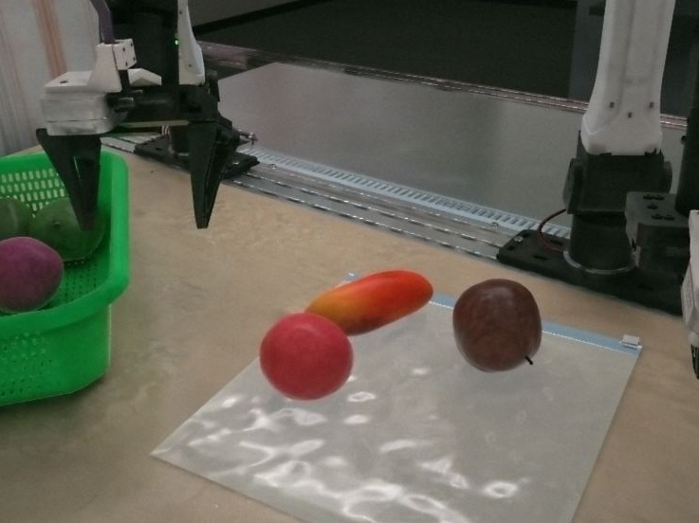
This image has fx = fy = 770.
Which is nearer to us in this shot, the red pink round fruit located at (x=321, y=363) or the point at (x=381, y=207)? Reply in plain English. -> In this photo, of the red pink round fruit located at (x=321, y=363) and the point at (x=381, y=207), the one closer to the camera is the red pink round fruit located at (x=321, y=363).
Give me the range from the camera to the dark brown round fruit located at (x=487, y=308). Reply in plain English. -> From the lens, the dark brown round fruit located at (x=487, y=308) is about 613 mm away.
Looking at this photo, what's the depth of the point at (x=645, y=384)? Reply in plain English. -> The z-distance from the camera to the point at (x=645, y=384) is 630 mm.
am i right that the point at (x=77, y=487) is further from camera than the point at (x=144, y=264) -> No
Guess how far the point at (x=47, y=128) is from the lens. Reply in plain English. -> The point at (x=47, y=128) sits 490 mm from the camera.
Is the point at (x=146, y=288) more distant from the camera than 2000 mm? -> No
Can you measure the dark brown round fruit located at (x=487, y=308) to the point at (x=77, y=487)? Reply in plain English. -> As the crow flies, the dark brown round fruit located at (x=487, y=308) to the point at (x=77, y=487) is 335 mm.
How far back from the lens is the point at (x=193, y=360)? Reply in plain English. -> Relative to the camera, the point at (x=193, y=360) sits at a depth of 685 mm.
